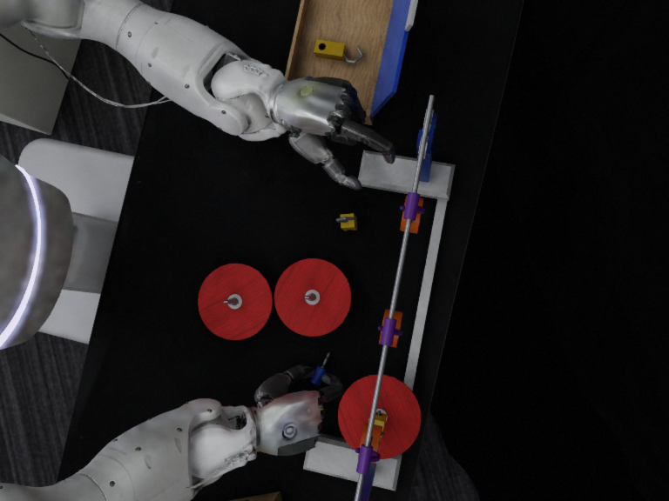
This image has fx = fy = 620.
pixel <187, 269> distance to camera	1068 mm
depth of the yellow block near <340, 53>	1006 mm
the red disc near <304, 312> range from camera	985 mm
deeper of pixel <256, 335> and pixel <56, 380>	pixel <56, 380>
